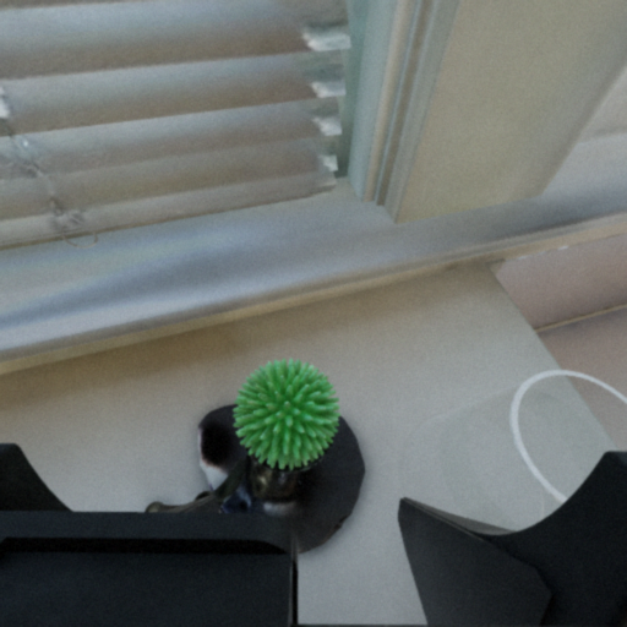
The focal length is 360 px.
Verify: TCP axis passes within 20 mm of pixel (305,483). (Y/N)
N
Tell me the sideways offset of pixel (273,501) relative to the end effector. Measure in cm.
2.0 cm left
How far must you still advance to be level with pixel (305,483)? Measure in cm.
About 4.9 cm
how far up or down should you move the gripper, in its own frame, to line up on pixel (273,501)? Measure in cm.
4.5 cm down
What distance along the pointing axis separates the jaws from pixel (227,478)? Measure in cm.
About 4.7 cm
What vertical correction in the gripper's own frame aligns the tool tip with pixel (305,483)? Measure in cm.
4.1 cm down
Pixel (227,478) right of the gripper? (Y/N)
N
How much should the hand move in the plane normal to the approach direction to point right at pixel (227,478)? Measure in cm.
4.7 cm left; 3.4 cm down
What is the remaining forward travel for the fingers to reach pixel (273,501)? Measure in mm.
About 40 mm
